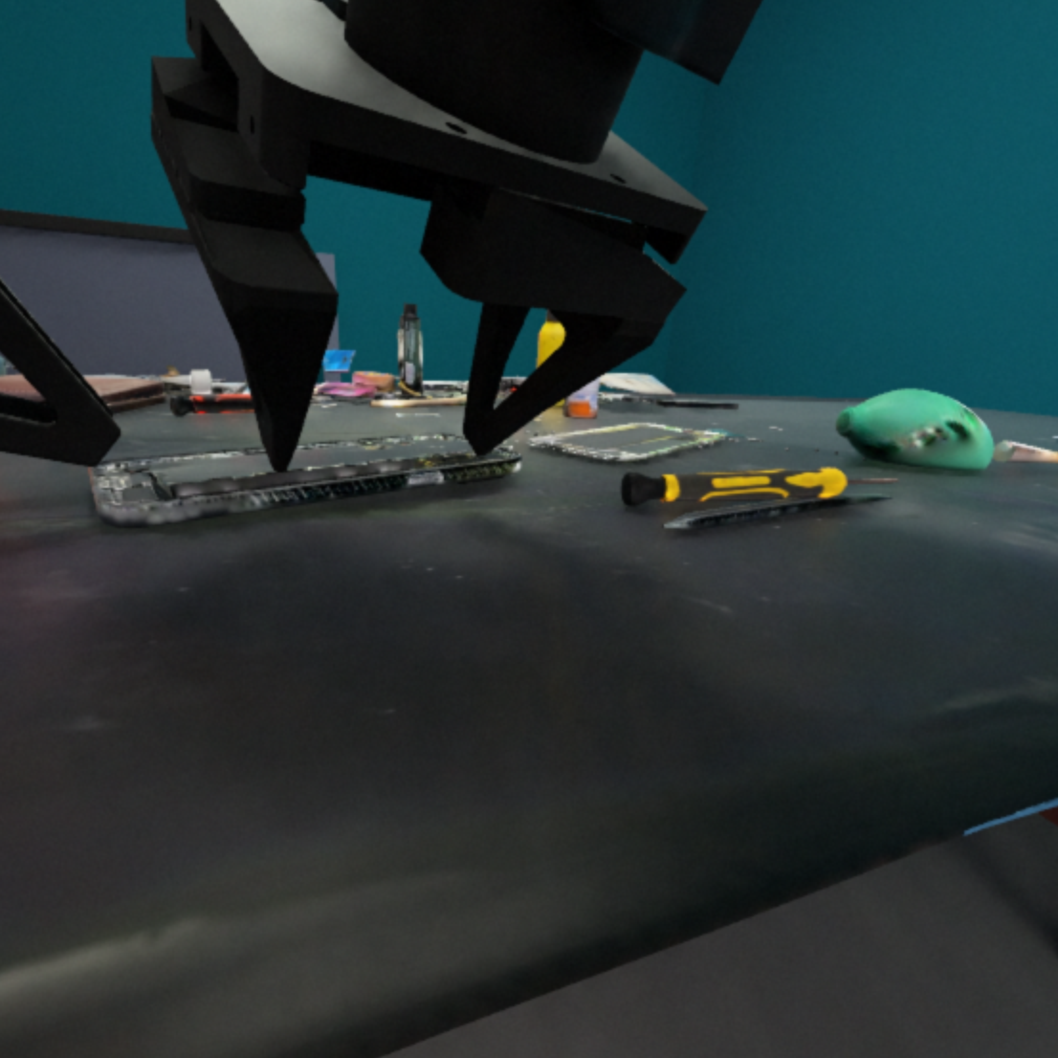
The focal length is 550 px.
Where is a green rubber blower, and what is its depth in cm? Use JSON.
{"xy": [915, 437], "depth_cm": 33.6}
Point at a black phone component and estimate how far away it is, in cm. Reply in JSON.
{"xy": [312, 467], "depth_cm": 19.3}
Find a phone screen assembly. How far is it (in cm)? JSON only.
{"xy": [657, 439], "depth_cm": 39.1}
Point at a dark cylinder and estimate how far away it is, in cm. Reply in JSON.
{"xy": [410, 328], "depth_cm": 59.7}
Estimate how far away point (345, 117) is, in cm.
8.3
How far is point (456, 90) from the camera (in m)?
0.096
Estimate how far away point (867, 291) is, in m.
1.445
